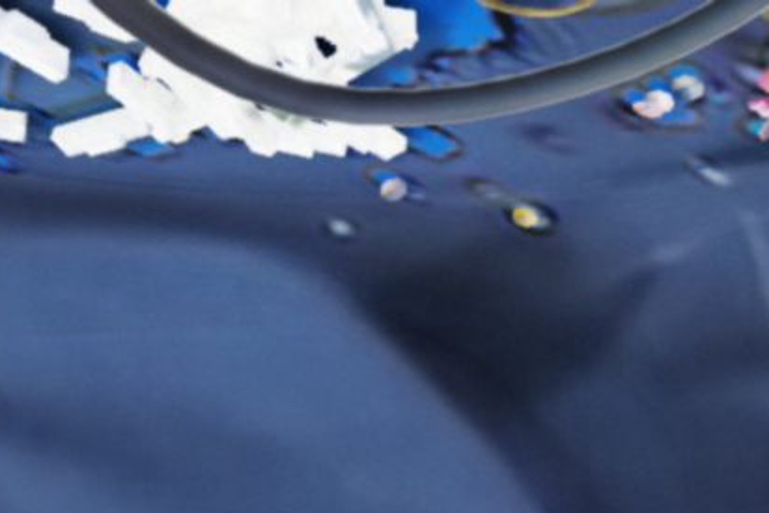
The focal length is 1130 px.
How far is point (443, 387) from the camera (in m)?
0.361
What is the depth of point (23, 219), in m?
0.354
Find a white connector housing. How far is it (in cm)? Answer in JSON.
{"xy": [4, 25], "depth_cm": 26.8}
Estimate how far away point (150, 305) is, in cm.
36.0
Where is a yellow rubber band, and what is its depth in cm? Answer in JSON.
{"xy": [540, 12], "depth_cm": 26.7}
